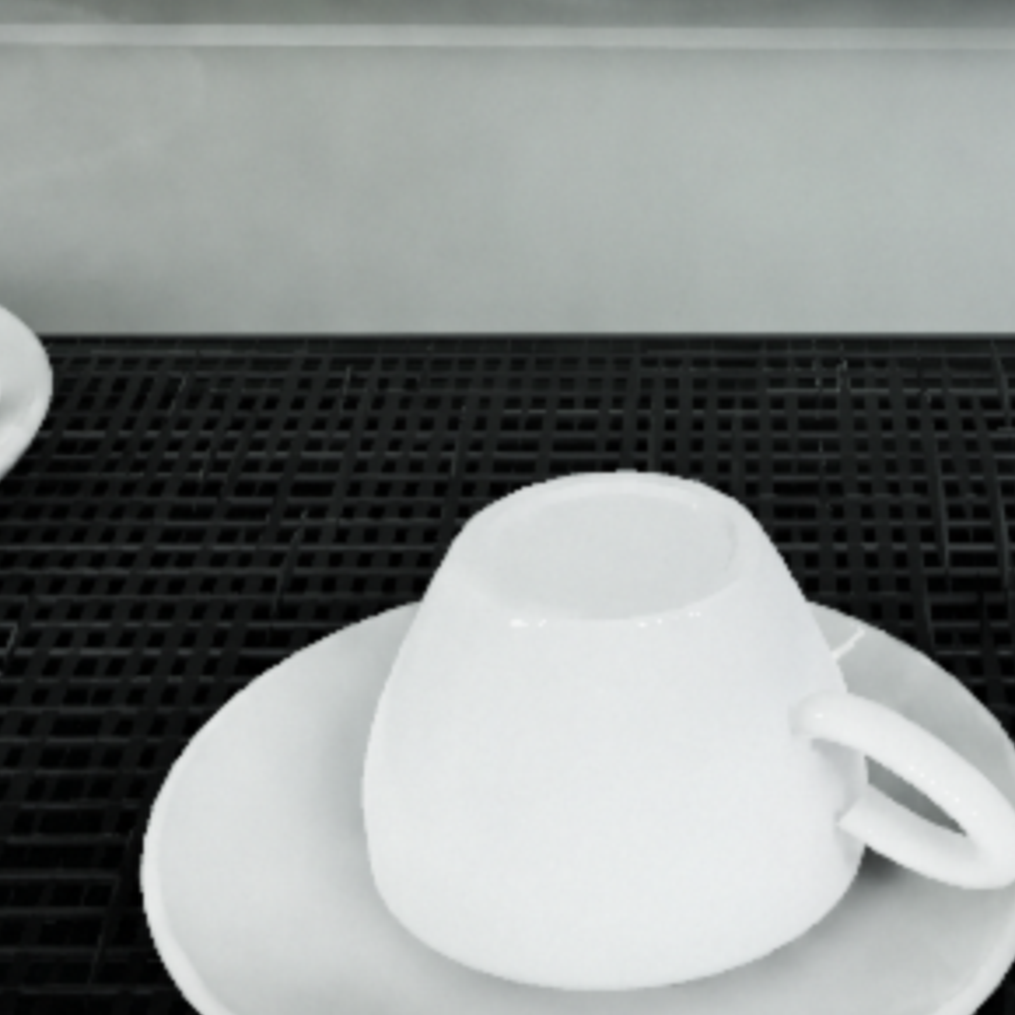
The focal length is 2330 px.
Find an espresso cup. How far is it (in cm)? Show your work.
Pixel: (603, 757)
Endpoints: (583, 476), (733, 965)
Apparent size = √((733 - 583)² + (965 - 476)²) = 511 px
Physical size ≈ 6.8 cm
Depth = focal length × physical size / apparent size = 2330 × 6.8 / 511 = 31.0 cm
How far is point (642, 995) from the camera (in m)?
0.30
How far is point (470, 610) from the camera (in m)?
0.29
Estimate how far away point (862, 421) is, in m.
0.45
